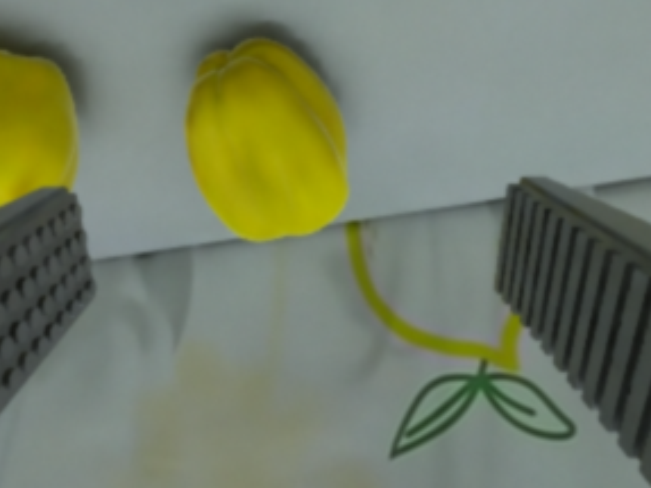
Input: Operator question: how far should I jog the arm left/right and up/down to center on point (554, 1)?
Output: 11.1 cm right, then 5.3 cm up.
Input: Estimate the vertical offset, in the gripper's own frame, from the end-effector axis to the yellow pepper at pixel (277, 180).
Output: 1.9 cm down.
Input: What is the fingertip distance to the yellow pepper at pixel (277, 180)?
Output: ~10.9 cm.
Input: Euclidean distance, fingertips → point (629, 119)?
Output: ~25.8 cm.
